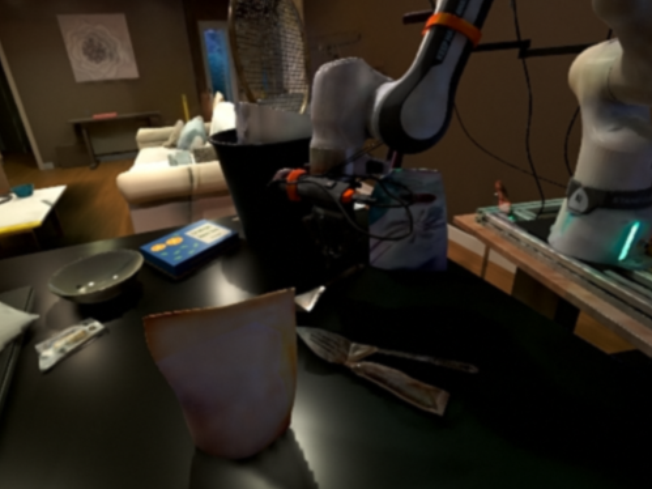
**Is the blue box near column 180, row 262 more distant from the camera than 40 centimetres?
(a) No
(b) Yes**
b

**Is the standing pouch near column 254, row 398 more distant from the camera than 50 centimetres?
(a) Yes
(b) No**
b

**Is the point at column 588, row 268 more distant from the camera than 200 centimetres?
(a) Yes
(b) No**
b

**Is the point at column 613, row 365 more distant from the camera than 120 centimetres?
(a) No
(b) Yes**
a

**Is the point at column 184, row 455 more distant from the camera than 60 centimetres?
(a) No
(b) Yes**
a

